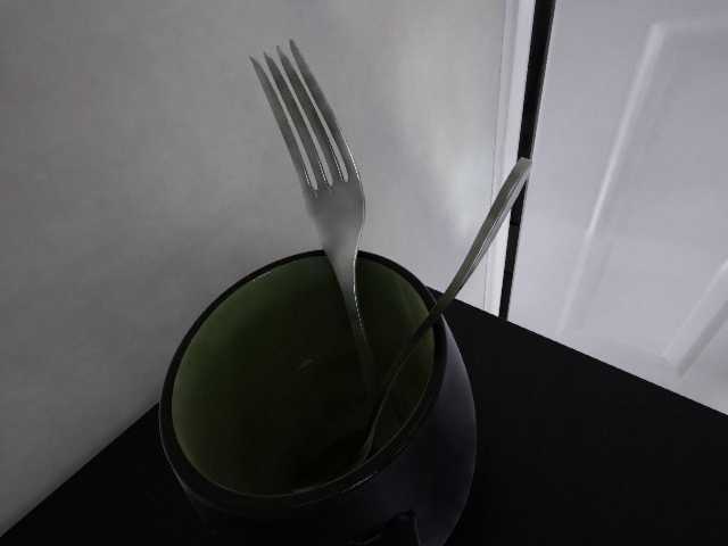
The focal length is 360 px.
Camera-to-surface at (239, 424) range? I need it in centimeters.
Its depth is about 15.7 cm.
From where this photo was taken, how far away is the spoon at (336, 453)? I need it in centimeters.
Roughly 17.6 cm.
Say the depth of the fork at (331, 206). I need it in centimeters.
Roughly 13.2 cm from the viewpoint.
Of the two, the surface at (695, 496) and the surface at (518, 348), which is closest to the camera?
Going with the surface at (695, 496).
